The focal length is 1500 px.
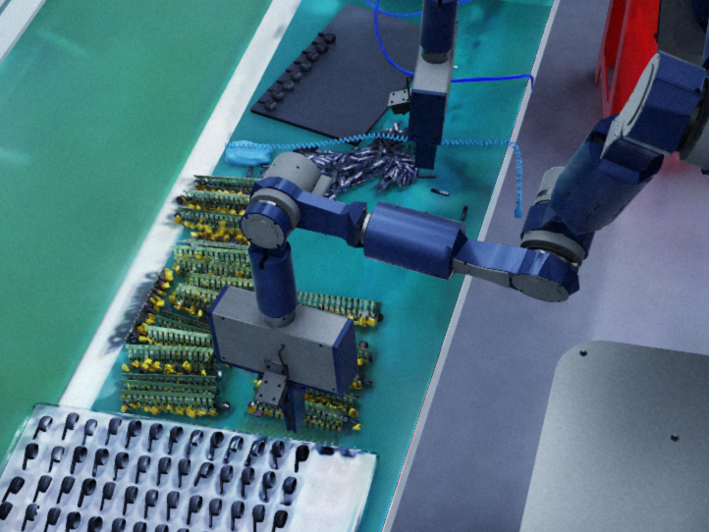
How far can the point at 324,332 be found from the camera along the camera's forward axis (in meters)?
1.576

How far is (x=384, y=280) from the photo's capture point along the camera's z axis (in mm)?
1971

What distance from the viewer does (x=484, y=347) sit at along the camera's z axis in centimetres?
282.6

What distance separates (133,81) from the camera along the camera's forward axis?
7.604 feet

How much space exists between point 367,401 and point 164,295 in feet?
1.091

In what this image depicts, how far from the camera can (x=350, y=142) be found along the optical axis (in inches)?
85.16

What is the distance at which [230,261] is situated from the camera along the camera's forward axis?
2007 millimetres

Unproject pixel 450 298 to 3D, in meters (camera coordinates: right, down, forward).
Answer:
(0.124, 0.043, 1.939)

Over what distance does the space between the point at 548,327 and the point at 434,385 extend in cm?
102.0

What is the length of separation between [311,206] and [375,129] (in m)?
0.704

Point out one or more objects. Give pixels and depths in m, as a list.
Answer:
- blue plastic bag (241, 155): 2.142 m
- circuit strip (146, 305): 1.951 m

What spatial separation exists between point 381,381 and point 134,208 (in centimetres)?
48.9

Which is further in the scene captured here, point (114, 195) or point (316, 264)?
point (114, 195)

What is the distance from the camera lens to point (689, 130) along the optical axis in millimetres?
1161

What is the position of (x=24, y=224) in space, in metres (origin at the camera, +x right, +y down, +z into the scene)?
(-0.466, -0.059, 2.109)

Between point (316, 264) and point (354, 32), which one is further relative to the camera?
point (354, 32)

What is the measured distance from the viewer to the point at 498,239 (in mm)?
3025

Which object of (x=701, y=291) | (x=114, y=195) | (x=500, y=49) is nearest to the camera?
(x=114, y=195)
